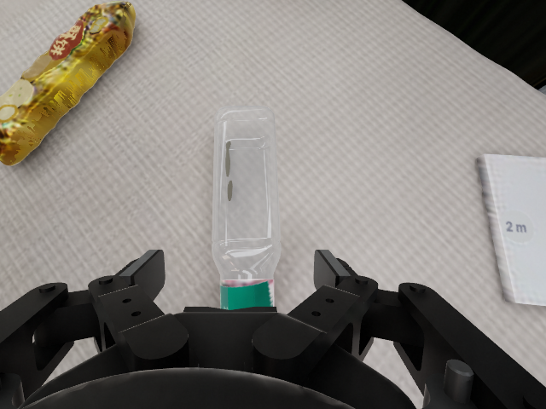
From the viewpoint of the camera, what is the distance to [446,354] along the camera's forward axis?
0.239ft

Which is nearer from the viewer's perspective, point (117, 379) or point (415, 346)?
point (117, 379)

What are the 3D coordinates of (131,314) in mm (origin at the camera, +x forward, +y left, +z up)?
(69, 40, -31)

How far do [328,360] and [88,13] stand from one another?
387 mm

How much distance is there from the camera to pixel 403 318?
98 millimetres

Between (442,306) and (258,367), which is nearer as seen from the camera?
(258,367)

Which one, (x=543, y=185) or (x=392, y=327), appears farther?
(x=543, y=185)

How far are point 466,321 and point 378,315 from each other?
27 millimetres

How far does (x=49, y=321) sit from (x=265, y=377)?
0.328ft

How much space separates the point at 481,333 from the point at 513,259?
240 mm

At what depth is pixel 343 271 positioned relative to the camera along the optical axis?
118 millimetres

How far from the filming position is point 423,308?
0.291ft

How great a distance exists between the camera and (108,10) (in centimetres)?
27.2

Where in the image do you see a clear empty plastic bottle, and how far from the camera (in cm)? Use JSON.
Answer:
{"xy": [245, 185], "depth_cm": 20.7}

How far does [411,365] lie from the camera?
0.09m

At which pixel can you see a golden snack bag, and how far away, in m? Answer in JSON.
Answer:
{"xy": [107, 29], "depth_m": 0.267}

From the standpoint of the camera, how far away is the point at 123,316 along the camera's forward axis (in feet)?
0.22

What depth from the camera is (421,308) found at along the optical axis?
88 mm

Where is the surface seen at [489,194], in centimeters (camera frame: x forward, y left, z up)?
(27.6, -21.1, 0.9)
